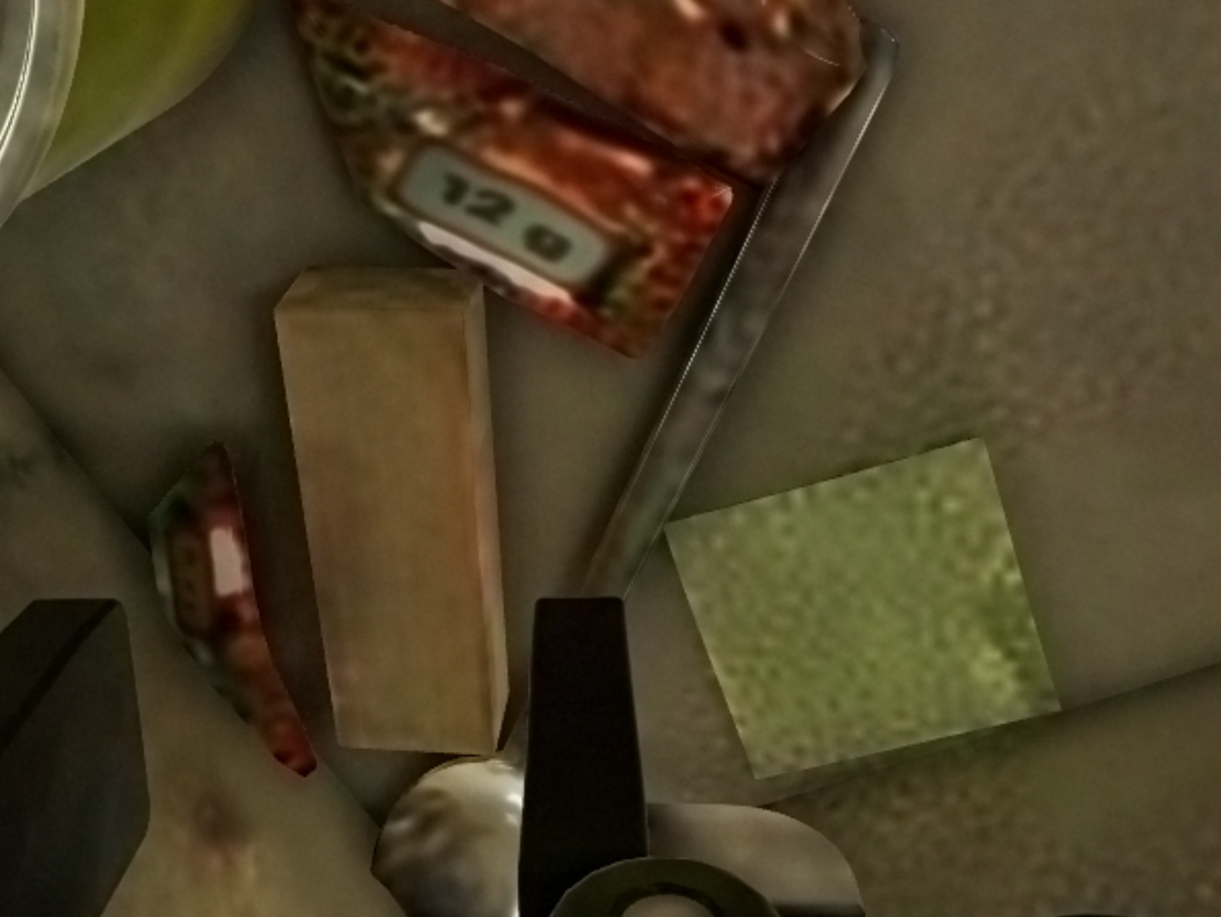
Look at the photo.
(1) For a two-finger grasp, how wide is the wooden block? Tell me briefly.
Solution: About 27 millimeters.
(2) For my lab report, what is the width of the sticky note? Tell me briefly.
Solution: Around 48 millimeters across.
